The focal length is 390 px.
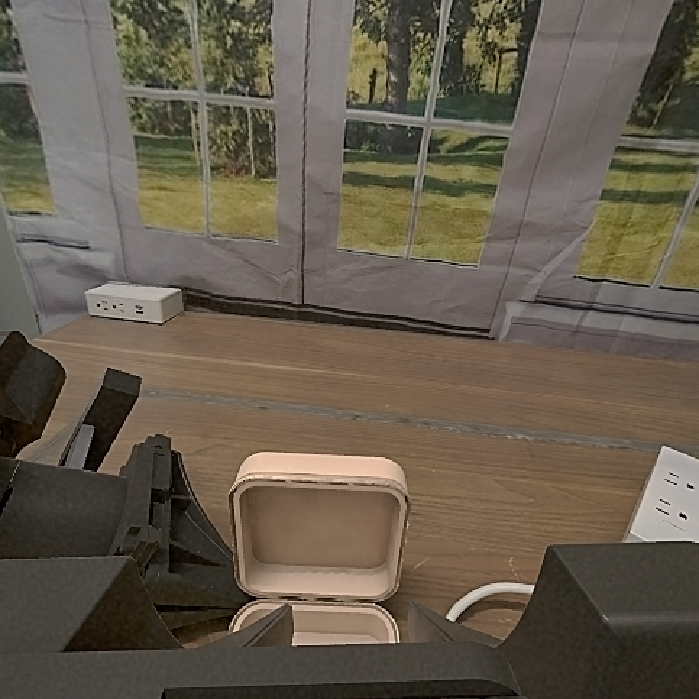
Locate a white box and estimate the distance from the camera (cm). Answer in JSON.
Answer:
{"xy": [123, 295], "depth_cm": 66.5}

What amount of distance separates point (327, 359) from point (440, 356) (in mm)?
183

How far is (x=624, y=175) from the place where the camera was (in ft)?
1.82

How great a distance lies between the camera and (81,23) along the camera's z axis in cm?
53.7

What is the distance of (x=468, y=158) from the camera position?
21.94 inches

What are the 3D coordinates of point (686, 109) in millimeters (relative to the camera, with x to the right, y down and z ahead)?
(459, -328, 515)

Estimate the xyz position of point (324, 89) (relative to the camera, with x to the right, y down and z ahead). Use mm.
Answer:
(-34, -366, 530)

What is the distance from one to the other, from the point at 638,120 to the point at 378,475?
62.7 centimetres

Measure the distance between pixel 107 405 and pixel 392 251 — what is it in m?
0.48

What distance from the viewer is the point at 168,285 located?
715 millimetres

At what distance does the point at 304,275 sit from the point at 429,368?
10.65 inches

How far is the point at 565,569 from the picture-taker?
4.3cm

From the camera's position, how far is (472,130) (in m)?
0.54

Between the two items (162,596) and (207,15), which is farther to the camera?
(207,15)

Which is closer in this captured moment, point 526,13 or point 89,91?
point 526,13

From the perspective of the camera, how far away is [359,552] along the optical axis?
258 millimetres

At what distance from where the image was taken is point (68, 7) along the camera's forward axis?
53.0cm

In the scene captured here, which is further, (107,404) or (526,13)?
(526,13)
